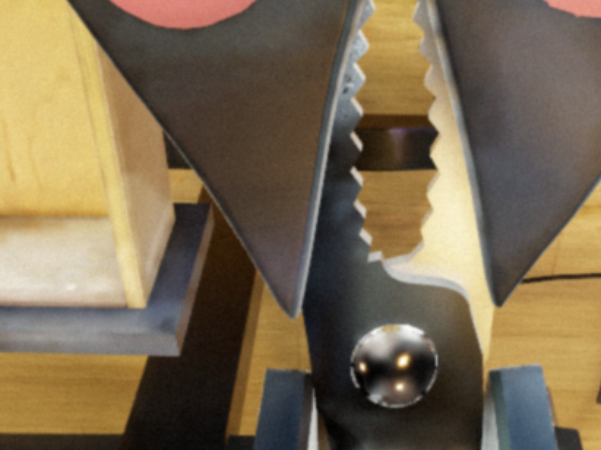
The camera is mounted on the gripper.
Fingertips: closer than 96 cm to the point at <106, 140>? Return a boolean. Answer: true
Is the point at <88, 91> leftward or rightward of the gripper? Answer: left
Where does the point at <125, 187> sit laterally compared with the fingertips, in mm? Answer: left 155 mm
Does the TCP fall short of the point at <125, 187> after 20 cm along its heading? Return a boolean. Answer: true
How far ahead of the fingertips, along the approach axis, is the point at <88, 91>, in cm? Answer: ~33.0 cm
